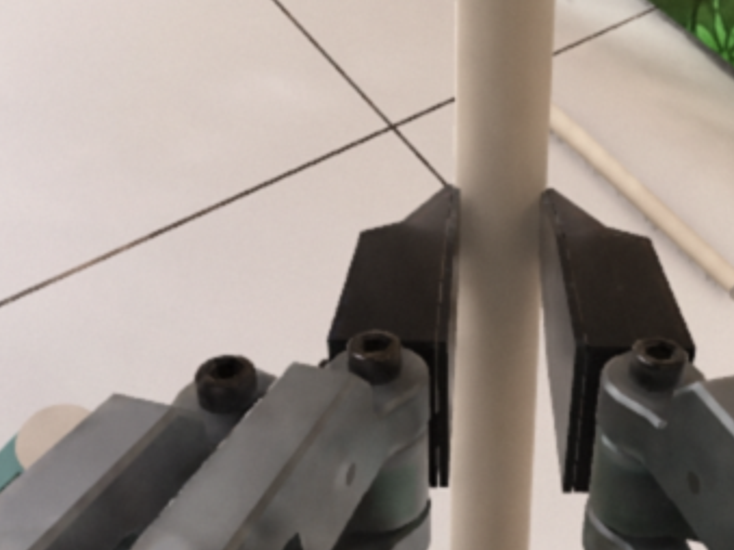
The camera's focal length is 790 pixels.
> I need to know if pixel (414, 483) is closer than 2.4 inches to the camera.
Nope.
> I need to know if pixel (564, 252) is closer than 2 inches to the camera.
Nope.
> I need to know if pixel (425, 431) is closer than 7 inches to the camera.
Yep.
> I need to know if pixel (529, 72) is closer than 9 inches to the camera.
Yep.
